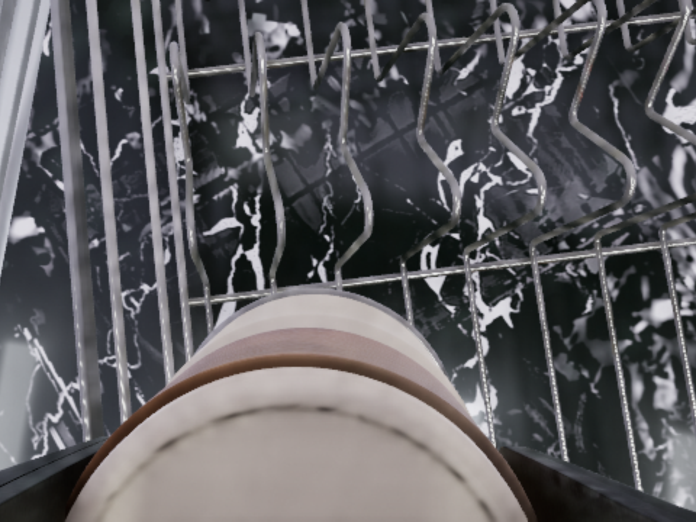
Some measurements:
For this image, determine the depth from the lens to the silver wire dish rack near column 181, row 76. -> 9.0 in.
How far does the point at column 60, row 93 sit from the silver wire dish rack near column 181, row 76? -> 2.5 in.
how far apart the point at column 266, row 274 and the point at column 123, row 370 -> 4.0 in.
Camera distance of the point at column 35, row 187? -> 11.3 in.
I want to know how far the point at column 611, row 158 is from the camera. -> 11.9 in.
